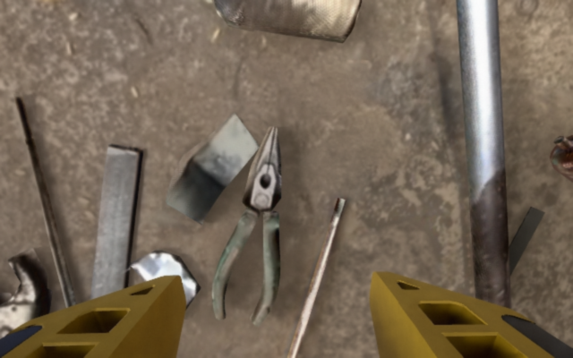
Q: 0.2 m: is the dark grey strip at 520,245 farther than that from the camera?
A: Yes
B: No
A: A
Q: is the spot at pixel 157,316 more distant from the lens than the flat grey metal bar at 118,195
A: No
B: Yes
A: A
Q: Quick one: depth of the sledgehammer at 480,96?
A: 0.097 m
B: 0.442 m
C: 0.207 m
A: C
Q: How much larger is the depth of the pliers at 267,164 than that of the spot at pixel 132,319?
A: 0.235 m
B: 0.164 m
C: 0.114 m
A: B
